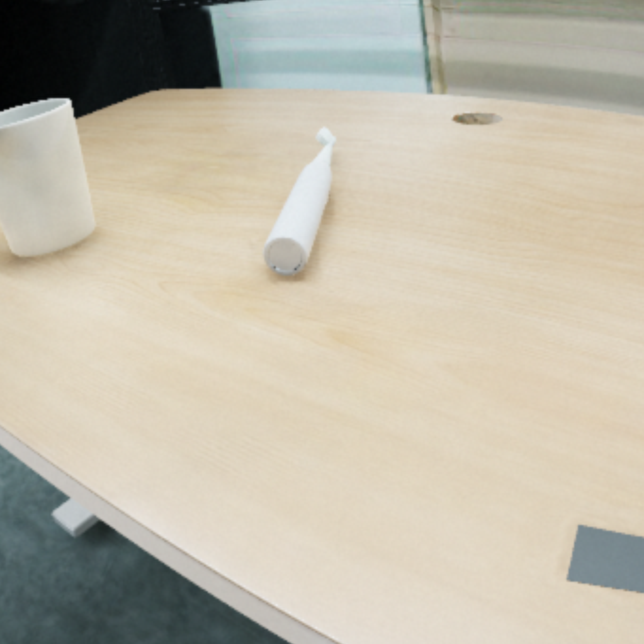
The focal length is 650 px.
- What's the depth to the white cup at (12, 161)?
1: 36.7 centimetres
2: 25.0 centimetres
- 1
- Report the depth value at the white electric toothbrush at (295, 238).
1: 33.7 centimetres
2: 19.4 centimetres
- 1
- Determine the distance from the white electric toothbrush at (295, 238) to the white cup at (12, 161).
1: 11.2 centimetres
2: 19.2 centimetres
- 2
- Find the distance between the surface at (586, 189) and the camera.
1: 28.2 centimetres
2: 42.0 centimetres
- 2
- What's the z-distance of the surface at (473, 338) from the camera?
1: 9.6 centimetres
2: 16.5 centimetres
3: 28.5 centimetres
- 3
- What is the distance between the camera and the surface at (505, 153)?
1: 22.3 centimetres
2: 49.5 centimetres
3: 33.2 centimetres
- 2
